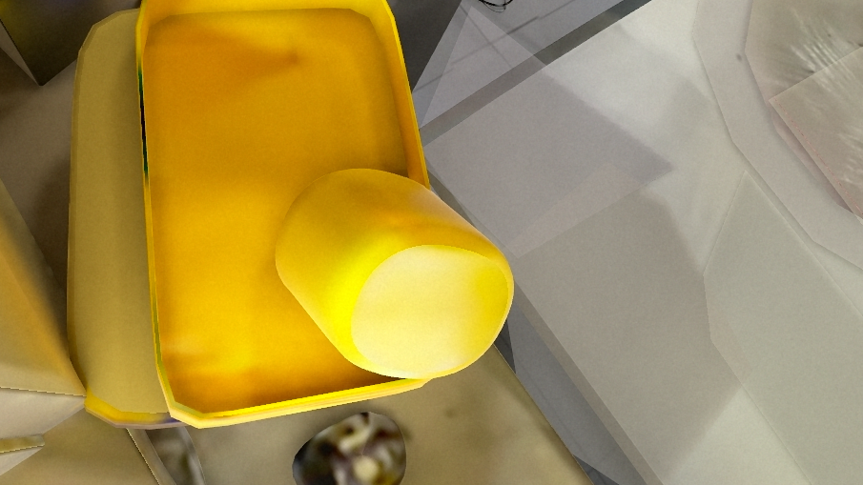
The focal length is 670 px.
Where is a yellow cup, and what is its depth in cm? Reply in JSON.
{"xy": [387, 275], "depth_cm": 21.7}
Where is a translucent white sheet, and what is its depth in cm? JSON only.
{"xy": [595, 339], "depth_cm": 43.4}
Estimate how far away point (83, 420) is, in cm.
26.7
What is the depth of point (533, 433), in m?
0.366
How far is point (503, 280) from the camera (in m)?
0.240
